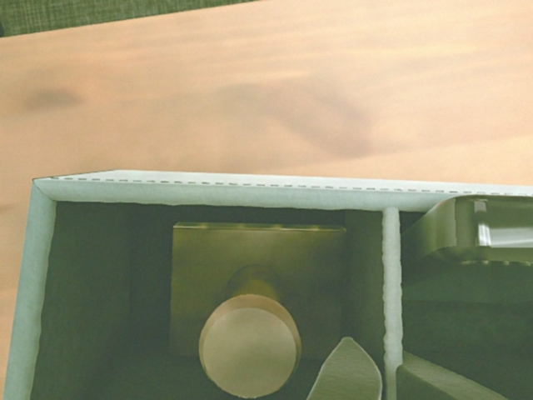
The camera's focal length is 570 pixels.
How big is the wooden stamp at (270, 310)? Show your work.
Physical span ≈ 6.1 cm
Edges: (170, 307), (341, 313)
Span in the image = sqrt((341 - 170)^2 + (313 - 307)^2) = 171 px
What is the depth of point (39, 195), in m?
0.140
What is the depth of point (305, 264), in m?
0.200
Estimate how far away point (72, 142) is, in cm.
29.3
